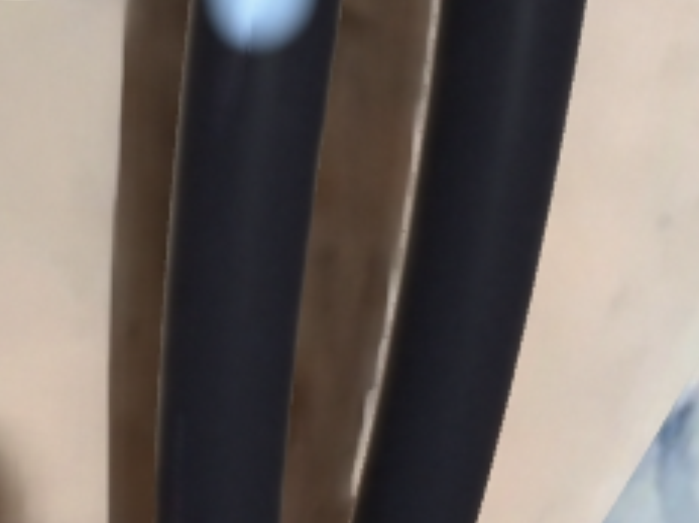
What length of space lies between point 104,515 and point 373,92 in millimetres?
68

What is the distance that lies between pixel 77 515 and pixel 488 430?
67 mm

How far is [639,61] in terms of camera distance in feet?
0.557

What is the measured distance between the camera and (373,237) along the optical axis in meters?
0.165

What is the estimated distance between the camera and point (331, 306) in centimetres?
16.7

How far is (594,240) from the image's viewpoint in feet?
0.582

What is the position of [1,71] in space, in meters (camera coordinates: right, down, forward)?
(-0.040, -0.022, 0.142)

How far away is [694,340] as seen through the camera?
0.622ft

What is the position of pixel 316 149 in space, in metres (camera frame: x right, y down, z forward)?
(-0.003, -0.010, 0.111)

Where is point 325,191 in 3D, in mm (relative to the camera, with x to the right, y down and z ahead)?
(-3, -9, 161)

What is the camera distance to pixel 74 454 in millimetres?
162

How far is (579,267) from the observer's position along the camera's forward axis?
0.584 feet

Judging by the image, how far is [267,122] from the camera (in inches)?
4.19

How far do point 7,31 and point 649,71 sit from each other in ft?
0.281

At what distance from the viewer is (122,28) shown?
145 millimetres
